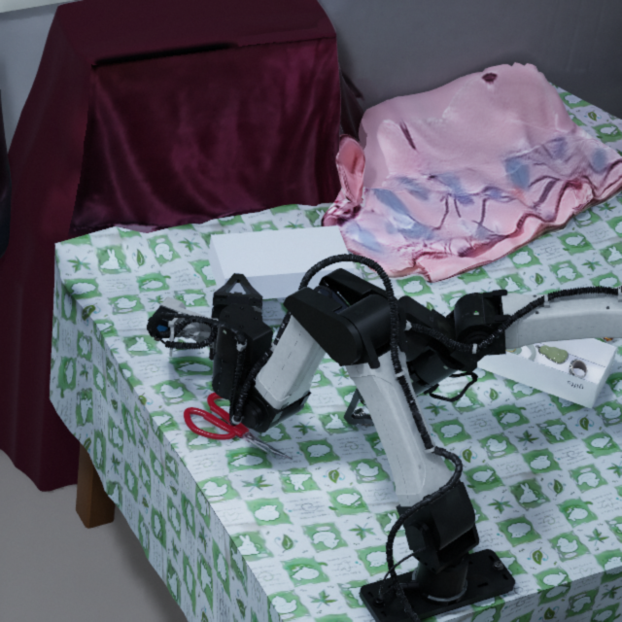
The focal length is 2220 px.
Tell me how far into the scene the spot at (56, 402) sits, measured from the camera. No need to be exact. Approx. 3.4 m.
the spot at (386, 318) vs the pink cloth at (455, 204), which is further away The pink cloth at (455, 204).
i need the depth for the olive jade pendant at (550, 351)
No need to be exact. Approx. 3.2 m.
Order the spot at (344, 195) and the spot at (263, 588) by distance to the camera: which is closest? The spot at (263, 588).
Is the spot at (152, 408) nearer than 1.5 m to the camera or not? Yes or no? No.
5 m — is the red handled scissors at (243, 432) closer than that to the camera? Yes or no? Yes.
